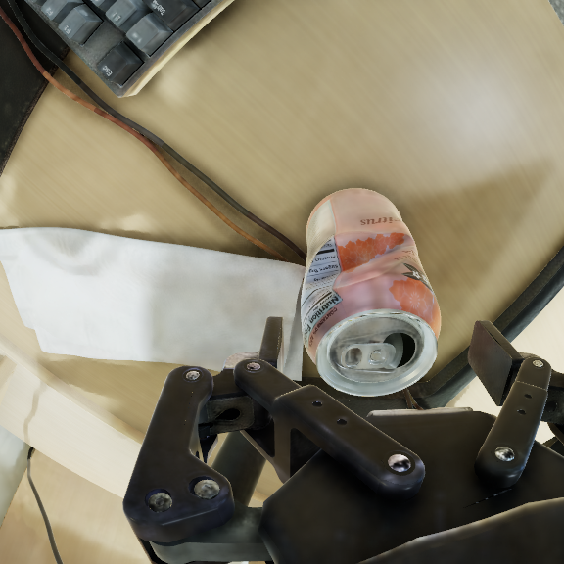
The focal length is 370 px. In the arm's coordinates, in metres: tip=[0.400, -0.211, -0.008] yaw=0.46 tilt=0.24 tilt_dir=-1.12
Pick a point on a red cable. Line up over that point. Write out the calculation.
Red cable: at (178, 176)
Spot straight below the gripper: (357, 236)
Offset right in the picture ≈ -0.120 m
Offset up in the picture ≈ 0.040 m
Picture right, in the arm's axes = (cos(yaw), sin(yaw)) = (cos(0.46), sin(0.46)) = (0.896, 0.444)
Picture up, in the arm's axes = (-sin(yaw), cos(yaw)) = (-0.444, 0.896)
Move = offset right * picture right + offset up * picture up = -0.120 * (0.896, 0.444) + 0.040 * (-0.444, 0.896) = (-0.125, -0.017) m
Target = tip + move = (0.400, -0.211) + (-0.125, -0.017) = (0.275, -0.228) m
Distance to move = sqrt((-0.125)^2 + (-0.017)^2) = 0.126 m
Already lined up (within 0.02 m)? 0.126 >= 0.02, so no
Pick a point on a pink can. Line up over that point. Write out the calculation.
Pink can: at (376, 263)
Spot straight below the gripper: (357, 236)
Offset right in the picture ≈ -0.002 m
Offset up in the picture ≈ 0.023 m, ignoring height (the point only appears below the landing spot because of the viewpoint)
Picture right, in the arm's axes = (cos(yaw), sin(yaw)) = (cos(0.46), sin(0.46)) = (0.896, 0.444)
Picture up, in the arm's axes = (-sin(yaw), cos(yaw)) = (-0.444, 0.896)
Move = offset right * picture right + offset up * picture up = -0.002 * (0.896, 0.444) + 0.023 * (-0.444, 0.896) = (-0.012, 0.020) m
Target = tip + move = (0.400, -0.211) + (-0.012, 0.020) = (0.388, -0.191) m
Distance to move = sqrt((-0.012)^2 + 0.020^2) = 0.023 m
Already lined up (within 0.02 m)? 0.023 >= 0.02, so no
